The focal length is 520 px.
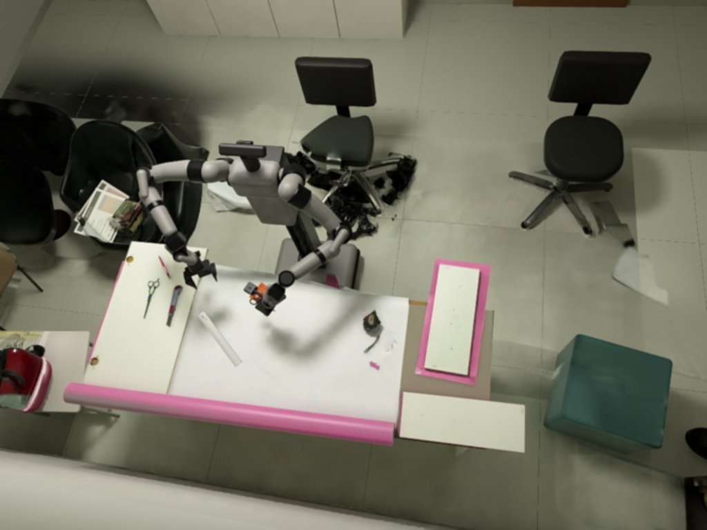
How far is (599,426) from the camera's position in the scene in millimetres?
2377

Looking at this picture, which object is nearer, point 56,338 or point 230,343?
point 230,343

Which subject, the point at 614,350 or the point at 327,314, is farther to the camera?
the point at 614,350

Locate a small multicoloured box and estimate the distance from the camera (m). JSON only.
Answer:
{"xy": [139, 212], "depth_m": 3.103}

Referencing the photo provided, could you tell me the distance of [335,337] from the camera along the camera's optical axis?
2208 mm

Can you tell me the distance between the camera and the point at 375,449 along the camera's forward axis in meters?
2.828

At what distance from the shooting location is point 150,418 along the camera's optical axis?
119.86 inches

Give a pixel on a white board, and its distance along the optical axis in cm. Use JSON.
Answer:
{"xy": [424, 412], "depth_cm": 200.8}

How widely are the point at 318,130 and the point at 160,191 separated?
3.298ft

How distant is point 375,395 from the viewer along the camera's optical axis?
82.27 inches

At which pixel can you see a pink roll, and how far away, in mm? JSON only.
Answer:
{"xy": [120, 401], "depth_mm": 2118}

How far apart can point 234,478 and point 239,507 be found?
133.6 centimetres

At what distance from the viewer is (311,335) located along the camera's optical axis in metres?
2.225

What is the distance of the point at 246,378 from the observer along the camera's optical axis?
7.157 ft

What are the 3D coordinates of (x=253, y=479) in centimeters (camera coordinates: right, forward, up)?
(-54.4, 283.9, -117.4)

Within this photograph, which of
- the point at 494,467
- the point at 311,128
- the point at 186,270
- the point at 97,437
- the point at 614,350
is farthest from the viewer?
the point at 311,128

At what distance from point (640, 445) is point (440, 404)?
107.2 centimetres

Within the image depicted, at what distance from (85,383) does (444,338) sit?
1544 millimetres

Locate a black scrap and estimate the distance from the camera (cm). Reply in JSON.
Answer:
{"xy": [404, 174], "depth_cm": 347.2}

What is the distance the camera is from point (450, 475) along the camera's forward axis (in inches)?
107.57

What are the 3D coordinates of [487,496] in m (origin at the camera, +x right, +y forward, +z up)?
(0.686, 2.671, -1.190)
